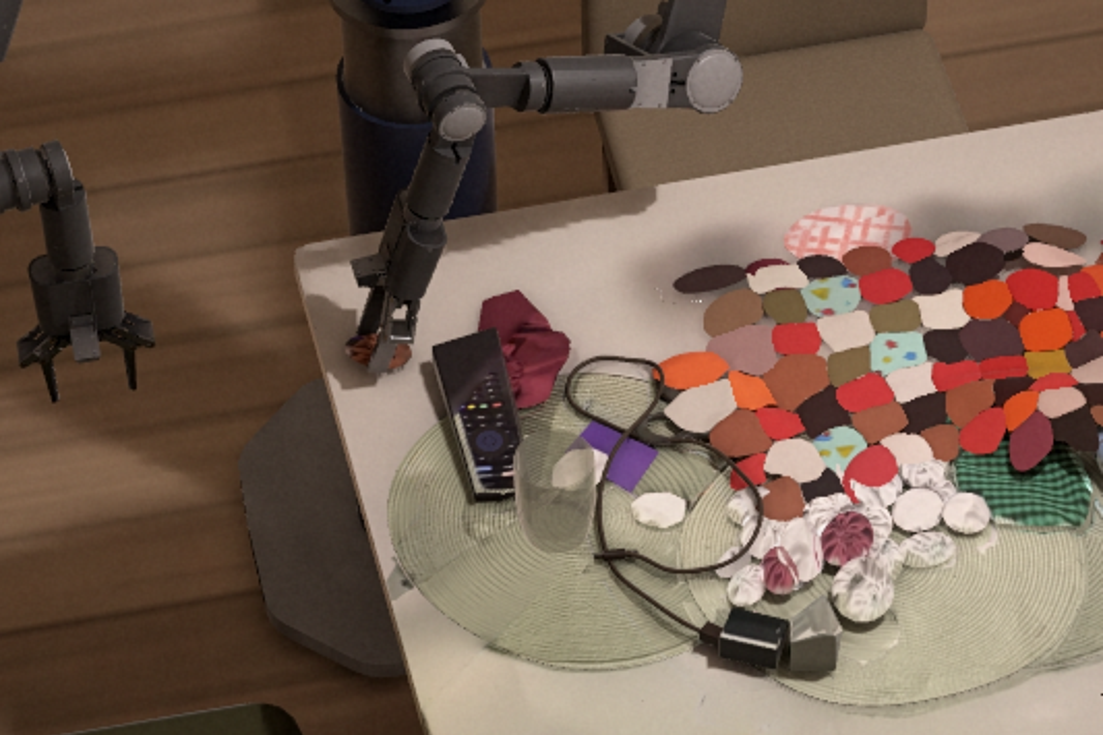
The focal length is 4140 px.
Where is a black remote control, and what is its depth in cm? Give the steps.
Location: (477, 369)
Opposite edges: (451, 426), (517, 409)
Size in pixels = sqrt((517 - 451)^2 + (426 - 409)^2) = 68 px
Physical size: about 7.3 cm
Depth = focal length * physical size / size in pixels = 4140 * 7.3 / 68 = 444.4 cm
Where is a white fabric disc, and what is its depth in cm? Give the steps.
Location: (930, 512)
Opposite edges: (891, 510), (943, 510)
Size in pixels = 943 - 891 = 52 px
Physical size: about 5.4 cm
Depth = focal length * physical size / size in pixels = 4140 * 5.4 / 52 = 429.9 cm
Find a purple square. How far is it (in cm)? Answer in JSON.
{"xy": [632, 464], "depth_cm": 438.2}
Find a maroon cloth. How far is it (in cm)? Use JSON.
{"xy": [526, 336], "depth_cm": 450.1}
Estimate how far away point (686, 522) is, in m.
4.327
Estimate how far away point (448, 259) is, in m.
4.603
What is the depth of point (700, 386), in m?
4.439
